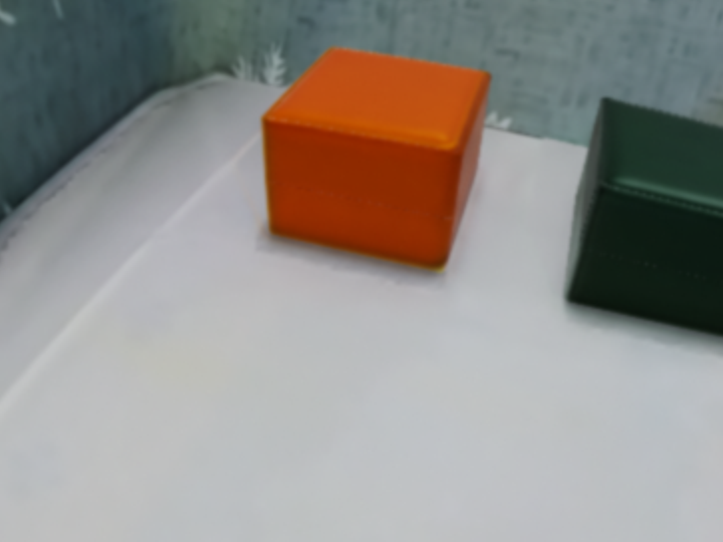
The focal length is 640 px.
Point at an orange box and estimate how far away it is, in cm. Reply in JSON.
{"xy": [333, 130], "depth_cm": 30.1}
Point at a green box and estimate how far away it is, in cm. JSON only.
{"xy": [684, 234], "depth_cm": 28.3}
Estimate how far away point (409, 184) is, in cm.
30.8
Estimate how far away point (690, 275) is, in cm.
29.6
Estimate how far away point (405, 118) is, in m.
0.311
